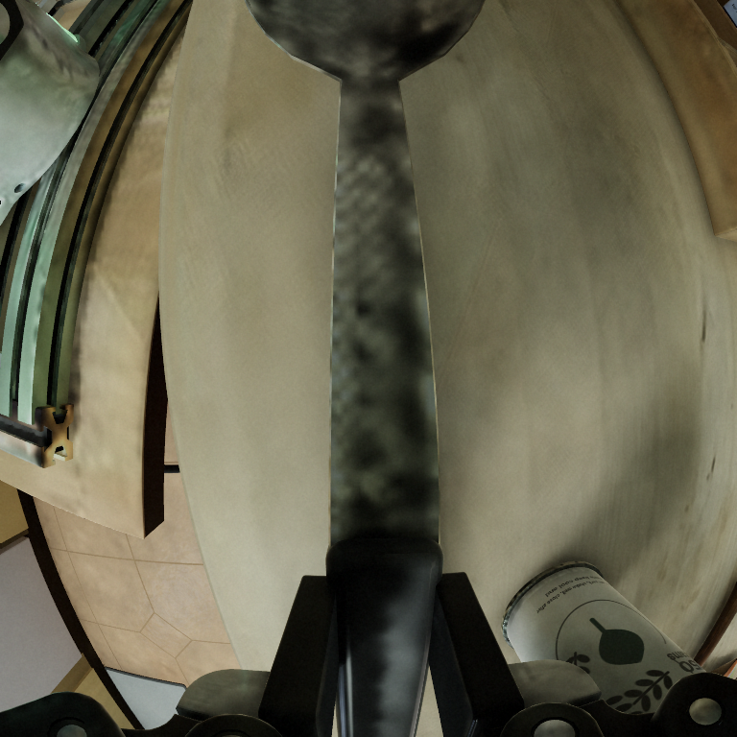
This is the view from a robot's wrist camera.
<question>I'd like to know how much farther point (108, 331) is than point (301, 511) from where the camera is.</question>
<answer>8.3 centimetres</answer>
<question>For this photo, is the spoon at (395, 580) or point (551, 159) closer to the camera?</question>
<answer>The spoon at (395, 580)</answer>
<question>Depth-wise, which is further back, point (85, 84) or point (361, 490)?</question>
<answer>Point (85, 84)</answer>
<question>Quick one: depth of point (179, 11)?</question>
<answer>19.3 centimetres</answer>
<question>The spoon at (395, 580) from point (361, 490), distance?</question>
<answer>1.8 centimetres</answer>
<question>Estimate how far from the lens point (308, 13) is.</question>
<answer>6.1 centimetres</answer>
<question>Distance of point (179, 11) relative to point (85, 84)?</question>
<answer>13.1 centimetres</answer>
